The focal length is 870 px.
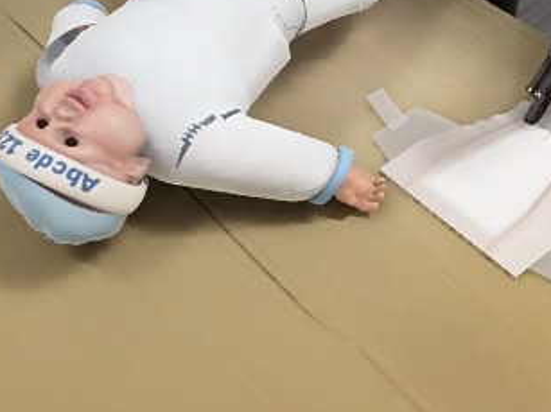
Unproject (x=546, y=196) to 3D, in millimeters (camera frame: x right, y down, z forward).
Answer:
(237, -9, 753)

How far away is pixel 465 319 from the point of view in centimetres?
69.0

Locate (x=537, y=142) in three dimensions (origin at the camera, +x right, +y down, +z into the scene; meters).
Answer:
(0.243, -0.059, 0.800)

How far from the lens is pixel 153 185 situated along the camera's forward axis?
815 mm

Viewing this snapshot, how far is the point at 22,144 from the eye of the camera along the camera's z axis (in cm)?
69.1

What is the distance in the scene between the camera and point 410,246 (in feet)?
2.438

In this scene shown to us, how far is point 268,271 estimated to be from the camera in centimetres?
73.8

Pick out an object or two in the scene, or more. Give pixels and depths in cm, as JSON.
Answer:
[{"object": "white diaper", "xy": [532, 214], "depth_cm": 74.3}, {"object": "baby doll", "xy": [69, 169], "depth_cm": 68.4}]

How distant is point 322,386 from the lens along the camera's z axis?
661 mm

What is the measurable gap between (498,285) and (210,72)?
11.67 inches

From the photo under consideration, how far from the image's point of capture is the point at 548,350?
0.665 metres

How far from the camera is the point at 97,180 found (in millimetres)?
697
